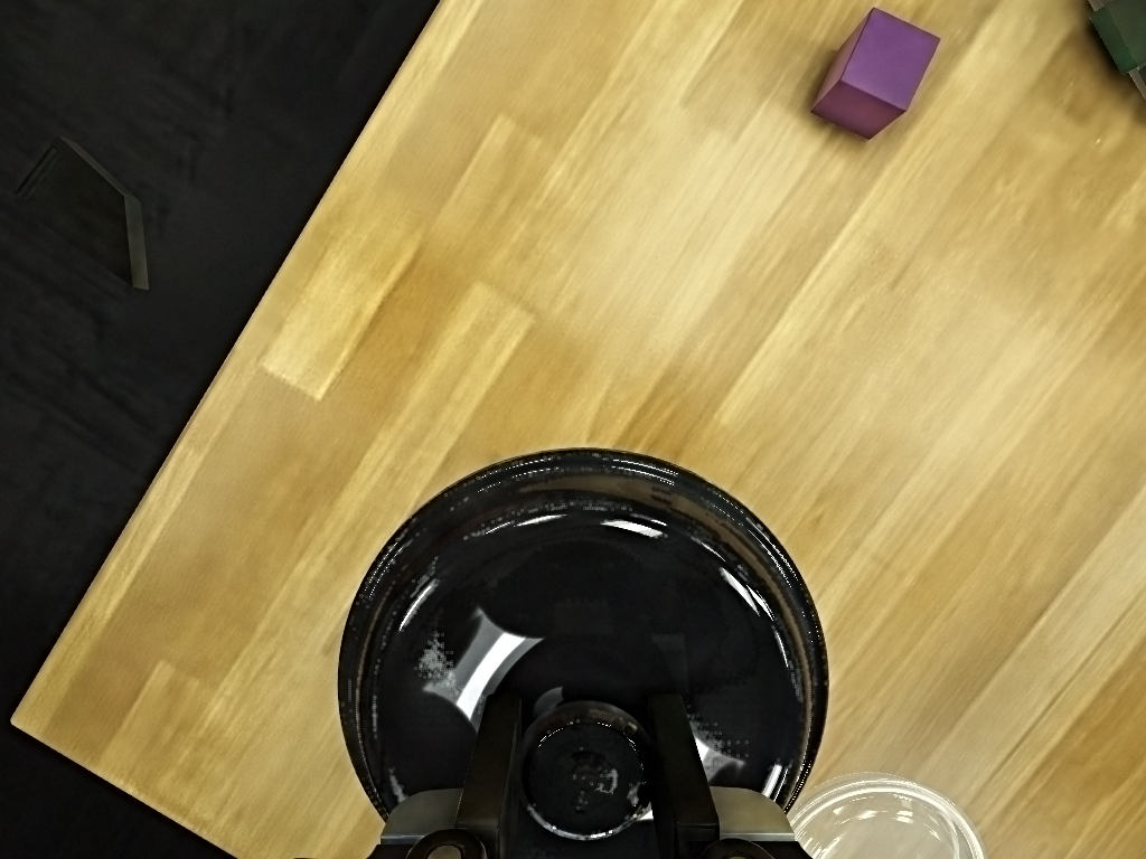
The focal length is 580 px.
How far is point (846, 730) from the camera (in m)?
0.25
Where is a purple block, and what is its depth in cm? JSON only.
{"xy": [874, 64], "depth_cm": 19.3}
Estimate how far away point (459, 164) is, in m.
0.22
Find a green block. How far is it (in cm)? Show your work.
Location: (1104, 24)
Edge pixels: (1096, 10), (1130, 70)
Size in pixels = √((1130 - 1096)² + (70 - 10)²) = 69 px
Actual size ≈ 2.5 cm
Distance from the camera = focal length × actual size / size in pixels = 580 × 2.5 / 69 = 21.0 cm
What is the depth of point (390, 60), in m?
0.92
